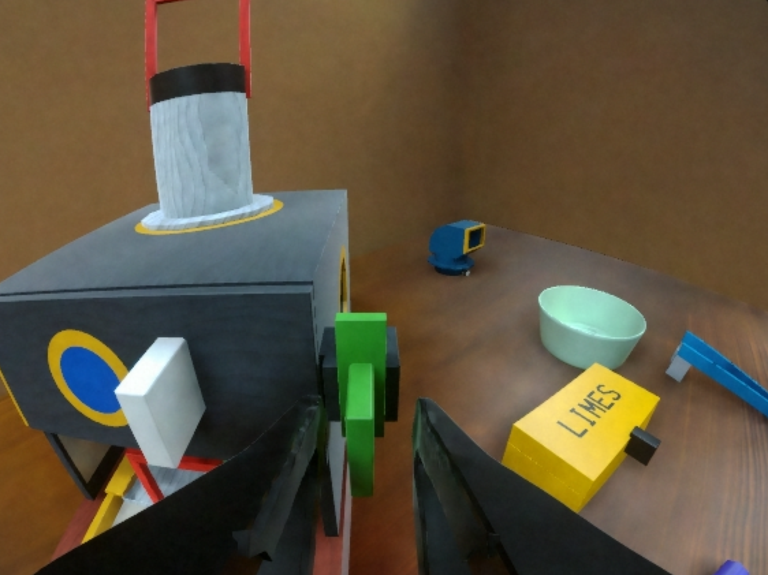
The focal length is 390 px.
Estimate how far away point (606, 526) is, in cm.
18.6
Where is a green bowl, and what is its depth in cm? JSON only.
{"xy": [597, 323], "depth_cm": 39.4}
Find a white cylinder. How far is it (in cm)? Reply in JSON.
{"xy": [219, 146], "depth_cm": 15.1}
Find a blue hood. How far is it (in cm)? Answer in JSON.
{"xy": [455, 239], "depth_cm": 52.1}
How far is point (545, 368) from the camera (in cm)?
34.5
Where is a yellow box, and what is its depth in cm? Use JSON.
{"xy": [576, 426], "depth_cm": 21.7}
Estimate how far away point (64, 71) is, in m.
0.24
